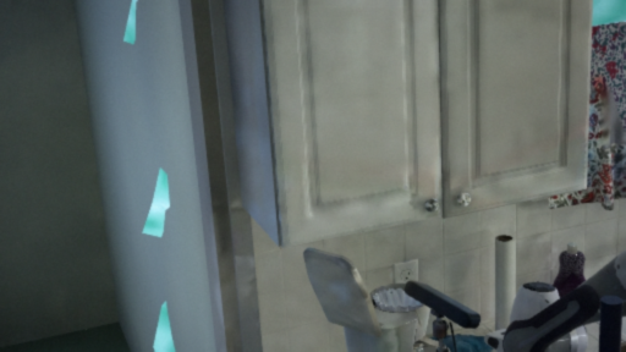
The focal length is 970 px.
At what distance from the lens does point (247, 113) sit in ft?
6.99

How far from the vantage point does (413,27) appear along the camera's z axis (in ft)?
6.62

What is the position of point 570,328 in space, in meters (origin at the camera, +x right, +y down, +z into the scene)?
(0.484, 0.286, 1.824)

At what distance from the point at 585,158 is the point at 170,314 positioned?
1538mm

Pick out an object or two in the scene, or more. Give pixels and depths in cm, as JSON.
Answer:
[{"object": "cabinet door", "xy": [536, 106], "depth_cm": 217.5}]

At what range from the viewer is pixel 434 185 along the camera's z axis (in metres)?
2.15

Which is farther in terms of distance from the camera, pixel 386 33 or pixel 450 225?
pixel 450 225

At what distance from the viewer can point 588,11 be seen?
215.0 cm

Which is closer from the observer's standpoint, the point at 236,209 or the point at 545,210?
the point at 236,209

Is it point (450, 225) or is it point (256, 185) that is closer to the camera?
point (256, 185)

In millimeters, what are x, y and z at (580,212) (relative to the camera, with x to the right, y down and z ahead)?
(746, 101, 2707)

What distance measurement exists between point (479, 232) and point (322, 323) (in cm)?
49.2

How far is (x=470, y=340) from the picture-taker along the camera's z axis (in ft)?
8.36

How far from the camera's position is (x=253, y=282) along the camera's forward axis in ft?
7.85

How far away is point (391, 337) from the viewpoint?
2.08 m

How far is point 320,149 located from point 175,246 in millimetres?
1000

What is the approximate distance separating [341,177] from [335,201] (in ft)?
0.17

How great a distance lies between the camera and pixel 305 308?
2484mm
